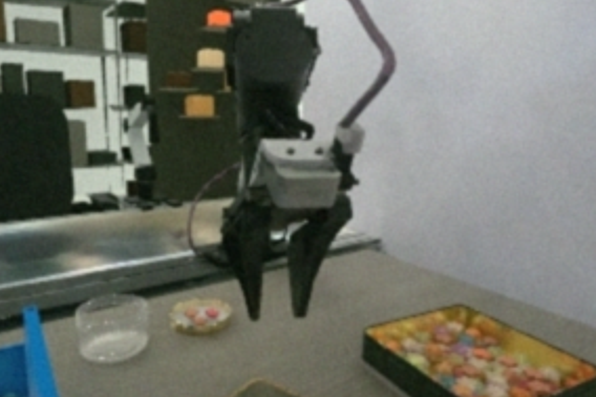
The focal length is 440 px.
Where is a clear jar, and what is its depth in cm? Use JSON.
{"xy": [108, 318], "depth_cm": 57.5}
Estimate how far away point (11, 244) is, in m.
0.927
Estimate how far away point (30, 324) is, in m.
0.368
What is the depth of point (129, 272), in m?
0.776
